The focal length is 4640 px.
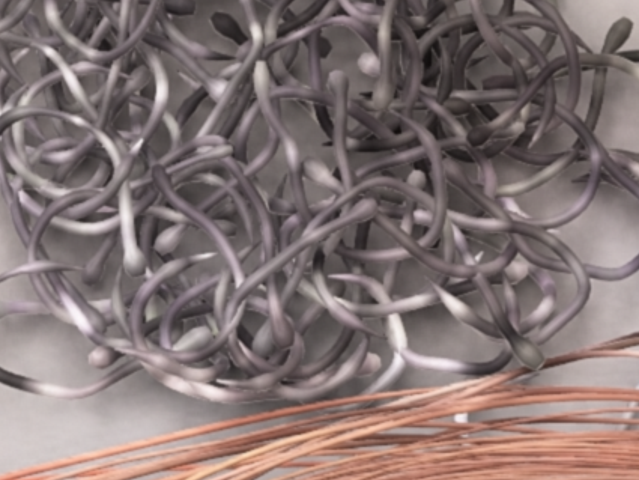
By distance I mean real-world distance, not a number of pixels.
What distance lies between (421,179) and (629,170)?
1.14 inches

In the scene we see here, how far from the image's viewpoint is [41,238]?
587 millimetres

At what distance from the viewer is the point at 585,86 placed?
0.618 m

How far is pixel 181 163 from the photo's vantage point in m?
0.589

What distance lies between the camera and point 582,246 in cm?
60.8

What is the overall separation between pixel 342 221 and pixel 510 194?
0.092 ft

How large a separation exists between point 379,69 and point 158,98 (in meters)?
0.029

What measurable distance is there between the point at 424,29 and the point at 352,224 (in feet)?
0.090

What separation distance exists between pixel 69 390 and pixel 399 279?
0.162ft

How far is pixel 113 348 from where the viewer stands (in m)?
0.581

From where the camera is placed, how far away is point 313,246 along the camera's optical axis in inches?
23.69

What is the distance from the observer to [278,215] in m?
0.601

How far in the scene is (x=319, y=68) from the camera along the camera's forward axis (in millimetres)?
598

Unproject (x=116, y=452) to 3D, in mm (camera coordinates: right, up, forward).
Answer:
(-25, -26, 577)

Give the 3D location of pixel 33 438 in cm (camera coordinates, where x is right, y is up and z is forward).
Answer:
(-3.6, -2.5, 58.4)

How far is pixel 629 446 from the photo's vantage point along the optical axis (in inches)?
23.18

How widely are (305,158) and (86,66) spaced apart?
0.031 meters

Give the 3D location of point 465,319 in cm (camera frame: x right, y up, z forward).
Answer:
(1.8, -1.0, 58.7)
